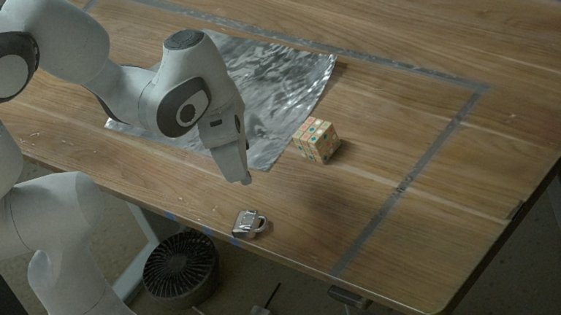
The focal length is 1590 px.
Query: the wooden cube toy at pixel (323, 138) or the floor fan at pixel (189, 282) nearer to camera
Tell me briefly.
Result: The wooden cube toy is in front.
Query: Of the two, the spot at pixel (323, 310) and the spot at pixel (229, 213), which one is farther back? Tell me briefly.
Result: The spot at pixel (323, 310) is more distant.
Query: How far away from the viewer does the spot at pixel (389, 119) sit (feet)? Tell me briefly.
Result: It's about 9.6 ft away.
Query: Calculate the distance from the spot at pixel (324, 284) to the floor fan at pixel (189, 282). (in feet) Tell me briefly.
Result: approx 1.1 ft
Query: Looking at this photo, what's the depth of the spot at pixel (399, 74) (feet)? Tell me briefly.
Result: Around 9.9 ft.
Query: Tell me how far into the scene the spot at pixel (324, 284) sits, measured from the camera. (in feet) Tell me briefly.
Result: 12.9 ft or so.
